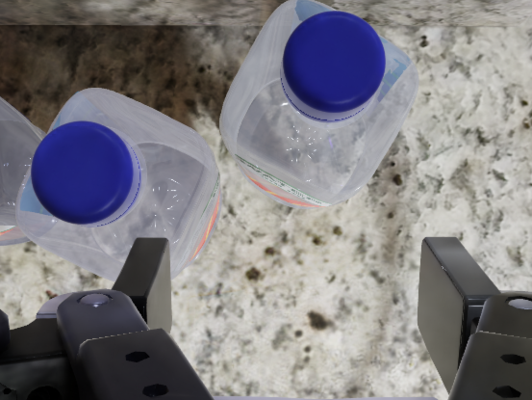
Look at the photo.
1. How far left or right of the fingertips is pixel [414, 136]? No need to be exact.
My estimate is 3in to the right.
2. Pixel [257, 217] within 5.1in of the fingers' ends?
no
3. Give the along-axis distance from the fingertip plane to pixel [414, 136]. No need to be exact.
Approximately 9in.
